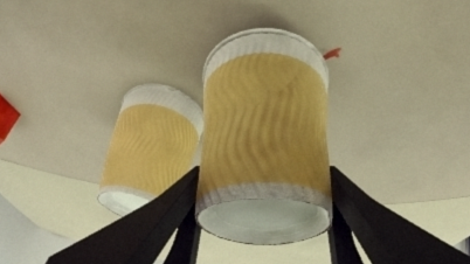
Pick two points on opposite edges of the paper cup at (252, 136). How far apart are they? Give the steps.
Real span ≈ 4.8 cm
Opposite edges: (203, 136), (326, 136)
Span in the image = 326 - 203 = 123 px
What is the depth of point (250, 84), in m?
0.11
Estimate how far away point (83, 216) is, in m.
0.42
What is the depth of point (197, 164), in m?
0.26
